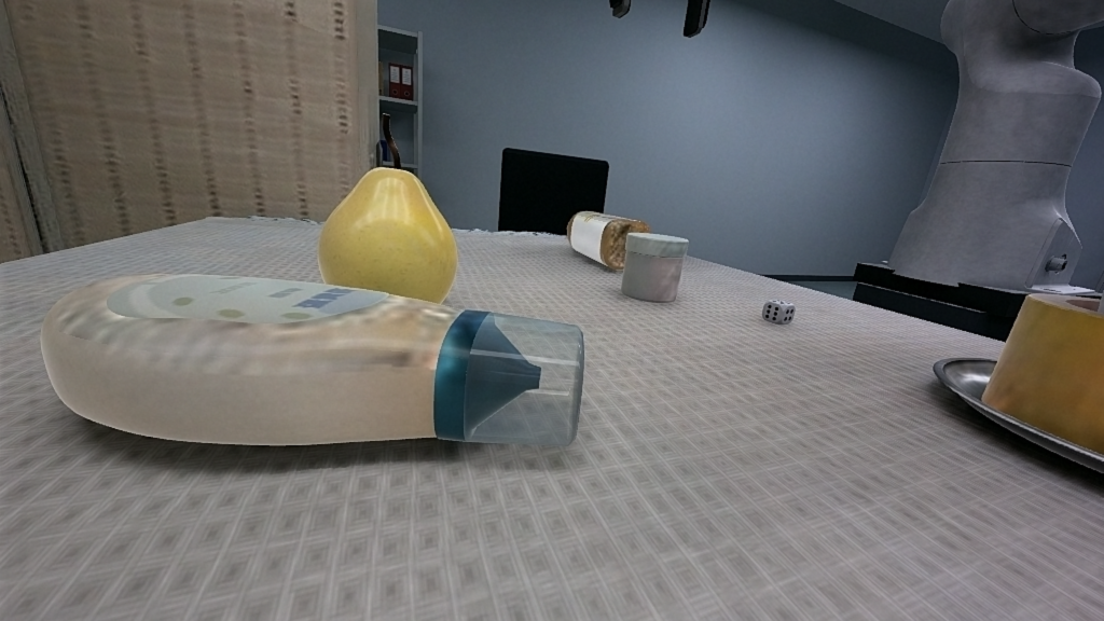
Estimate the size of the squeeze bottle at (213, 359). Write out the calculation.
True size: about 11.1 cm
Edge pixels: (41, 349), (466, 374)
Apparent size = sqrt((466 - 41)^2 + (374 - 349)^2) = 426 px
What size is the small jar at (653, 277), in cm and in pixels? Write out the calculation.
True size: about 4.8 cm
Edge pixels: (623, 273), (680, 282)
Apparent size = sqrt((680 - 623)^2 + (282 - 273)^2) = 58 px
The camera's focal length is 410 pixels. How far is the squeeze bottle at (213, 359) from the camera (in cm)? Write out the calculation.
Distance = focal length * true size / apparent size = 410 * 11.1 / 426 = 10.7 cm
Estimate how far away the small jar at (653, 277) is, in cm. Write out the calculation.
Distance = focal length * true size / apparent size = 410 * 4.8 / 58 = 33.9 cm
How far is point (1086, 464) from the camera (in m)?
0.145
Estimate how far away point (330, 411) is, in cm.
11.0
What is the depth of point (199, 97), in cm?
62.2
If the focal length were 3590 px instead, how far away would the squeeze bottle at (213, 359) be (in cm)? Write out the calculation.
Distance = focal length * true size / apparent size = 3590 * 11.1 / 426 = 93.5 cm
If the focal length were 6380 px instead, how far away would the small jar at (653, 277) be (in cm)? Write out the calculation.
Distance = focal length * true size / apparent size = 6380 * 4.8 / 58 = 528.0 cm
